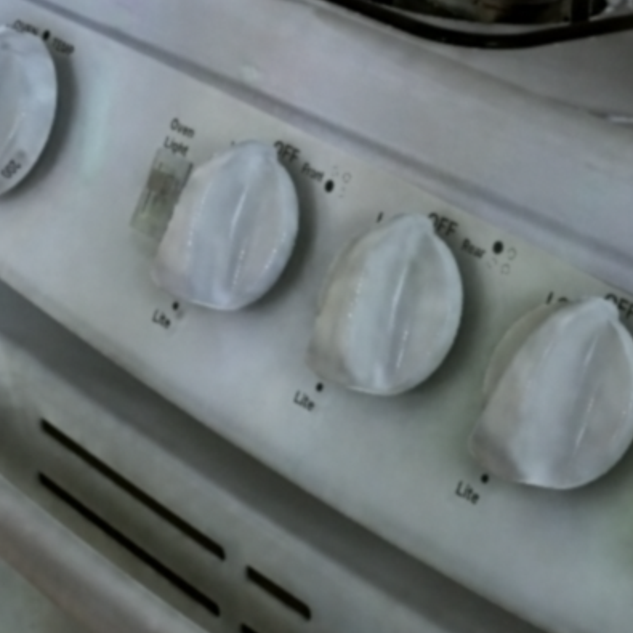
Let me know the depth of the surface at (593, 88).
74 cm

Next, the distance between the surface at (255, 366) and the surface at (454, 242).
8 cm

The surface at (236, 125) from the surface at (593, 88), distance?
12 cm

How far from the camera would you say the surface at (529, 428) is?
65 cm

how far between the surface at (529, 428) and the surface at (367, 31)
17 cm

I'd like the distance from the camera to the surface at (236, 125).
79 cm

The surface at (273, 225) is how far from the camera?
75 cm

